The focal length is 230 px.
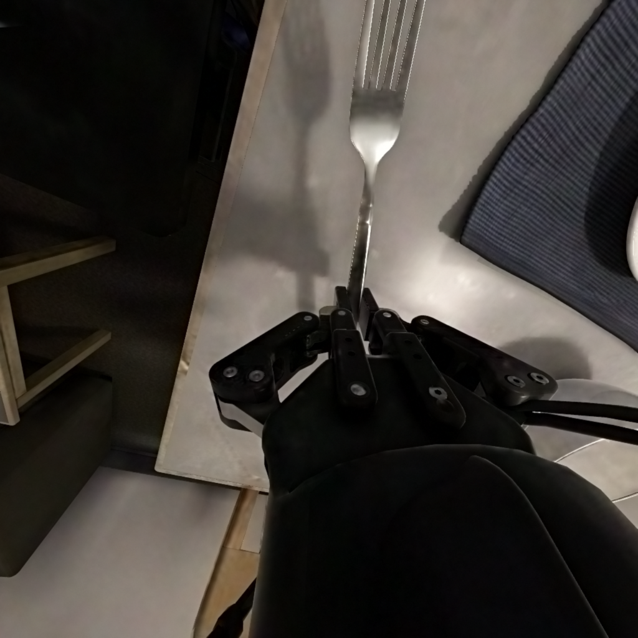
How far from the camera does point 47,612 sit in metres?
0.973

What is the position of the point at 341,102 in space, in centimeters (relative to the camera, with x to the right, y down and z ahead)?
(1.4, -13.4, 14.1)

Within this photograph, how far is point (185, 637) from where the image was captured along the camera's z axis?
1.064 meters

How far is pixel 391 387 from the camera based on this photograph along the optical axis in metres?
0.082

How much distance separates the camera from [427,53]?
5.20 inches

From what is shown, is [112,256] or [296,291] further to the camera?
[112,256]

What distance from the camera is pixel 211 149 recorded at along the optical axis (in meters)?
0.675

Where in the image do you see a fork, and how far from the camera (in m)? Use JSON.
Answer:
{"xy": [366, 126], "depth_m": 0.111}

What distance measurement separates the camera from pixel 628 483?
249mm

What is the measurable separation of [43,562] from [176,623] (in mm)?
684

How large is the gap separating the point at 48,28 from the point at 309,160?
173mm

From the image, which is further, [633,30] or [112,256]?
[112,256]

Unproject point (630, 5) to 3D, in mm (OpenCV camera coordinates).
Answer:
(167, -168, 123)

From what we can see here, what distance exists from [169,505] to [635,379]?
2.018m

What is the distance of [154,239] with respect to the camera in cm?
88.9

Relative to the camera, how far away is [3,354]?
0.612 meters

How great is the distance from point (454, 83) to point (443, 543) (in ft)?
0.701

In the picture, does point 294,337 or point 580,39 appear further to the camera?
point 580,39
